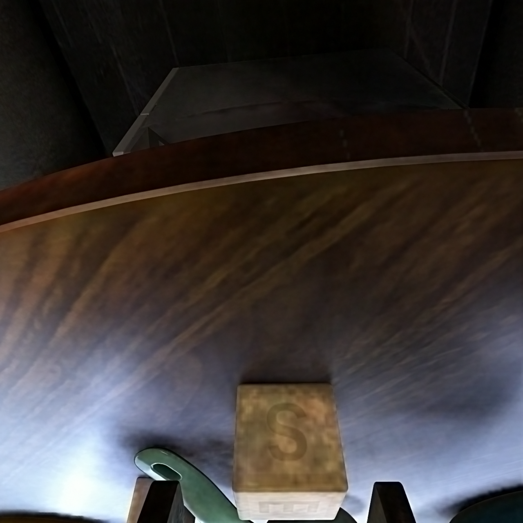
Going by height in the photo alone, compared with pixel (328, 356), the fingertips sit lower.
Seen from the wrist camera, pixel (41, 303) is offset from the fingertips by 58mm left.
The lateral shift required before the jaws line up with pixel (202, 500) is 29mm left.
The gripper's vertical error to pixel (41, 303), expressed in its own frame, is 56mm up.
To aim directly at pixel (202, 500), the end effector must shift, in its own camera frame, down.
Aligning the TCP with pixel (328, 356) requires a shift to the right.
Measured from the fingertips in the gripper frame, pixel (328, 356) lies 16mm right, 34mm up and 17mm forward.
